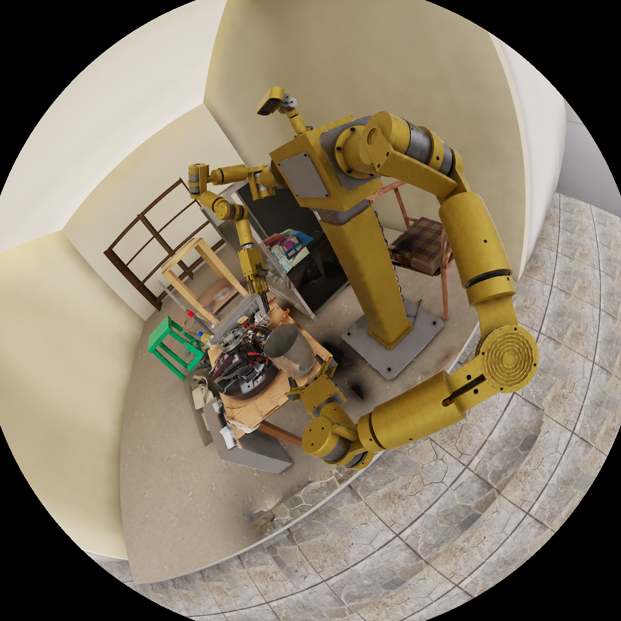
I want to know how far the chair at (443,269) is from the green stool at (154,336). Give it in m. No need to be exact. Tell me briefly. roughly 2.09 meters
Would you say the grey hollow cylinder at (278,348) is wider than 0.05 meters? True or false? true
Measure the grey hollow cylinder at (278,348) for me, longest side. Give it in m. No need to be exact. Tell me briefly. 0.18 meters end to end.
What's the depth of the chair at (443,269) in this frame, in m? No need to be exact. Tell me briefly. Close to 0.87 meters.
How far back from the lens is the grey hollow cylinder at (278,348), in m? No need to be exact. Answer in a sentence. The depth is 0.78 meters.
